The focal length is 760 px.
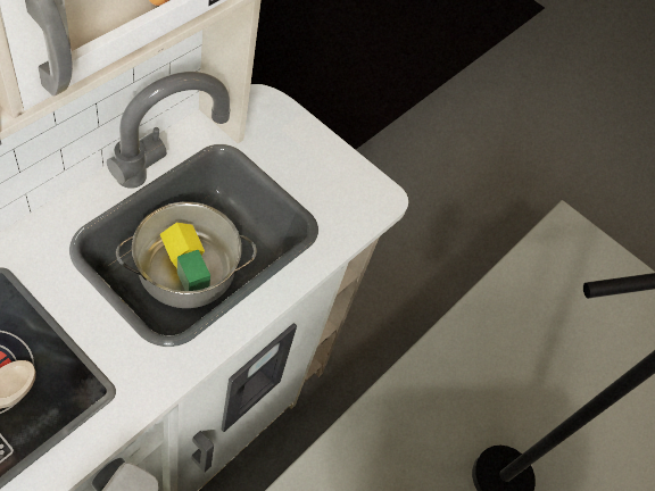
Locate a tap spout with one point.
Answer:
(185, 84)

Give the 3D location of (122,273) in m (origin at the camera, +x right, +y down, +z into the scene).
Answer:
(-0.237, 0.032, 0.868)

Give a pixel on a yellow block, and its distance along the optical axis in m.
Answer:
(185,236), 0.863 m

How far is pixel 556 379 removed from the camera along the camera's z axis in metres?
0.956

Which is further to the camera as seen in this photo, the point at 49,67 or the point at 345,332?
the point at 345,332

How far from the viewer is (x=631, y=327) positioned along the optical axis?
1016mm

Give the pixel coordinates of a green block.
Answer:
[195,268]

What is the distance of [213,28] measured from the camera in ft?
2.680

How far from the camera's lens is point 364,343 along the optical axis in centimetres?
142.7

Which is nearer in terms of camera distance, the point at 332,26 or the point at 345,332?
the point at 345,332

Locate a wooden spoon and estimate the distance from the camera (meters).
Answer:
(13, 373), 0.714 meters

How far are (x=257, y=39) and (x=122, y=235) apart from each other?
105.7 centimetres

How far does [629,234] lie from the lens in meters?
1.679

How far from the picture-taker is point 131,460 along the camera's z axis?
79.4 cm

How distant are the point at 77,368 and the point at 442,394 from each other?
42.9cm

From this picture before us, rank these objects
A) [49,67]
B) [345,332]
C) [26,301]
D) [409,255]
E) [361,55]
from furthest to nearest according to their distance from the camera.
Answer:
[361,55], [409,255], [345,332], [26,301], [49,67]

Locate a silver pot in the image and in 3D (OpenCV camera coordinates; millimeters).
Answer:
[155, 257], at (-203, 14, 885)

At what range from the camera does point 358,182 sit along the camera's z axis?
3.022ft

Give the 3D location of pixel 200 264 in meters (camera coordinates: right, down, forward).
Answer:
(-0.142, 0.021, 0.845)

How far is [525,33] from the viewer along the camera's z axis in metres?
1.987

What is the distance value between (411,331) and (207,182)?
2.150ft

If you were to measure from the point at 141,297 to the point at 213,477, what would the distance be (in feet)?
1.673
